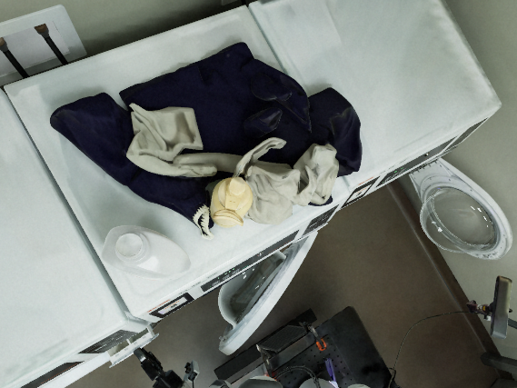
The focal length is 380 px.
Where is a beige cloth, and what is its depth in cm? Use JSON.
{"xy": [317, 171], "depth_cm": 99.3}
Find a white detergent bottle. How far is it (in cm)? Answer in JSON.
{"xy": [171, 256], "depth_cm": 78.1}
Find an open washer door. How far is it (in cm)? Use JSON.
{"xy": [447, 220], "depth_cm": 185.4}
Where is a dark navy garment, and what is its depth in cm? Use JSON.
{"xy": [229, 103], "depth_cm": 103.3}
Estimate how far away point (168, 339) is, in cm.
199.5
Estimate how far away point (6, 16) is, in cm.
92.4
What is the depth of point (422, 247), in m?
2.504
